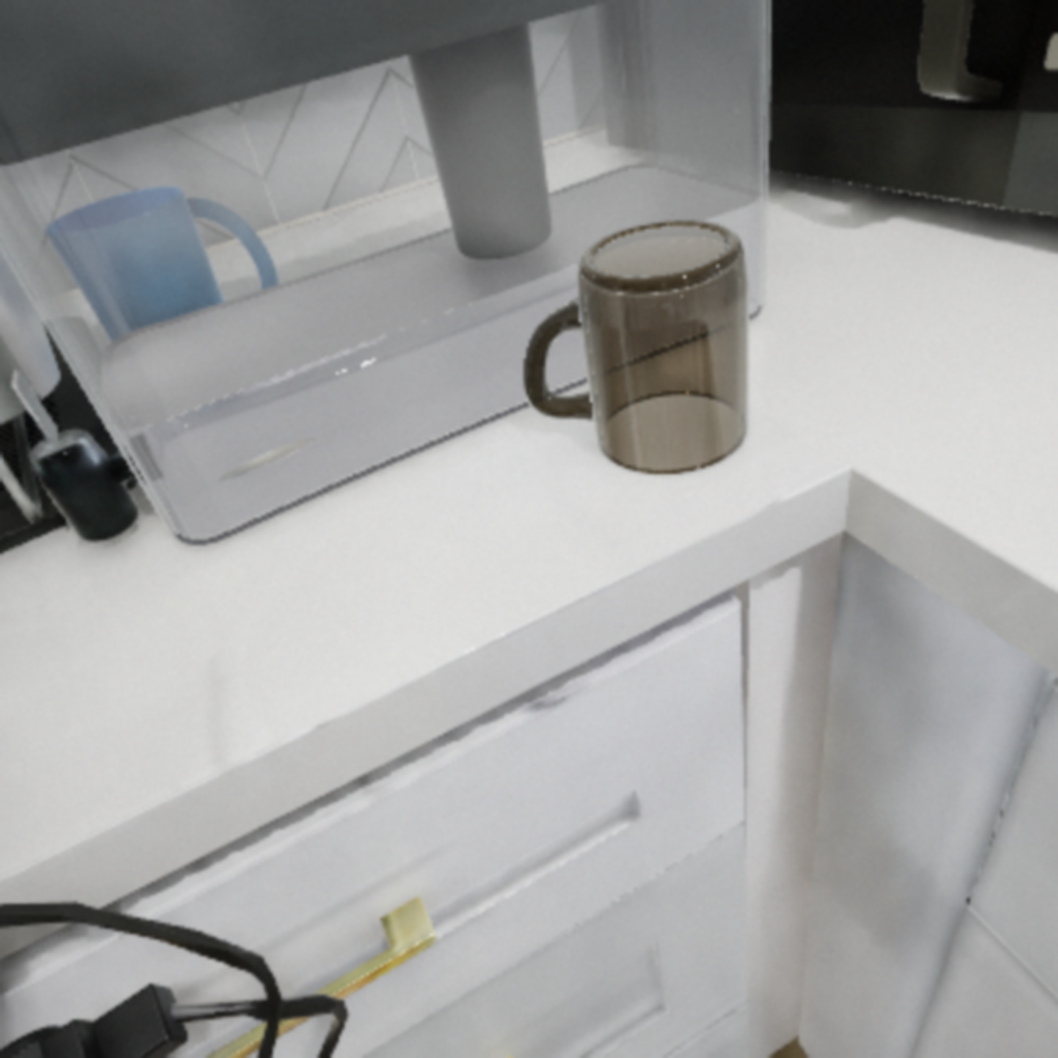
Looking at the picture, what's the actual width of the transparent brown mug at (679, 304), in inches? Return JSON.
Answer: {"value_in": 3.9}
